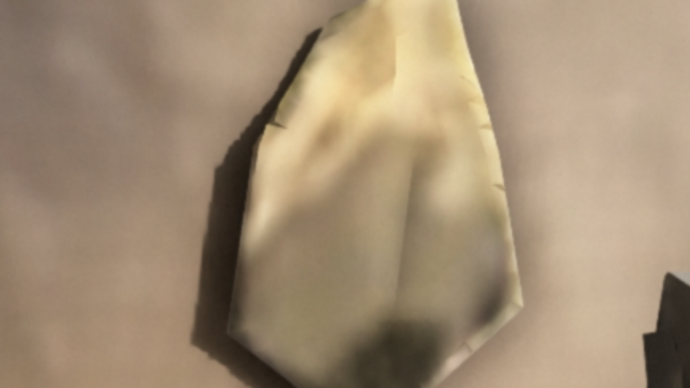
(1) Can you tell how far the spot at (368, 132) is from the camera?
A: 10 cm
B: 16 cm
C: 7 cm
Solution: A
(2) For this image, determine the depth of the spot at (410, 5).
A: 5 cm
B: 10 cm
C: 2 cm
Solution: B
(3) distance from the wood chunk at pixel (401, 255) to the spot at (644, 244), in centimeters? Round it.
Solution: 2 cm
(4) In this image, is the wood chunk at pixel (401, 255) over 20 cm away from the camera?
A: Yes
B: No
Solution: B
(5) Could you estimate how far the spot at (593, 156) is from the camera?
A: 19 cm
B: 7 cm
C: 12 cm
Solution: C
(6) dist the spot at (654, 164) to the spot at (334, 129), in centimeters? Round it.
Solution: 3 cm
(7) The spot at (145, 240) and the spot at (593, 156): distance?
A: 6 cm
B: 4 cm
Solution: B
